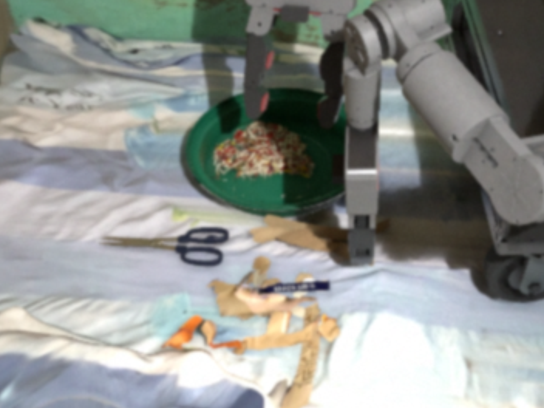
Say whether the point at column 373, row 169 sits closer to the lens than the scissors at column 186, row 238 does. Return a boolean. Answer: True
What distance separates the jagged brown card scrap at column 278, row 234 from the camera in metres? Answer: Roughly 1.42 m from the viewpoint.
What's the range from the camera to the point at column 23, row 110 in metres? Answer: Its depth is about 1.73 m.
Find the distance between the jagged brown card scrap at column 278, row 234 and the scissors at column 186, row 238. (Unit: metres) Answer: Around 0.17 m, point to point.
